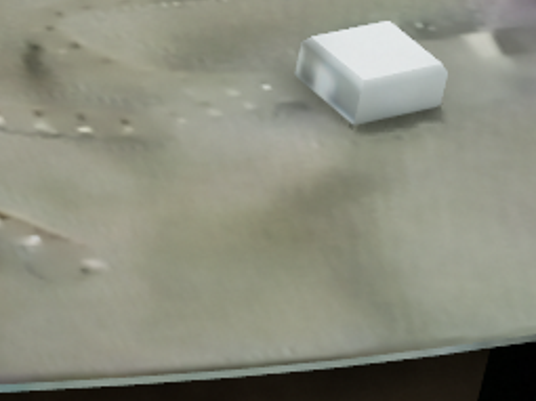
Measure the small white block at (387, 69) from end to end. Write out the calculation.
Physical span ≈ 6.2 cm
Edge pixels: (309, 86), (437, 59)
Span in pixels = sqrt((437 - 309)^2 + (86 - 59)^2) = 131 px
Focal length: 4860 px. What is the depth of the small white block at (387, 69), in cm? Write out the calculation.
Depth = focal length * physical span / span in pixels = 4860 * 6.2 / 131 = 230.0 cm
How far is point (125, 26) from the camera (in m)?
2.329
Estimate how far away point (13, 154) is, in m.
2.211
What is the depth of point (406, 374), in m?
2.198
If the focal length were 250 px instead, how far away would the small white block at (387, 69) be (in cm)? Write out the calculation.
Depth = focal length * physical span / span in pixels = 250 * 6.2 / 131 = 11.8 cm
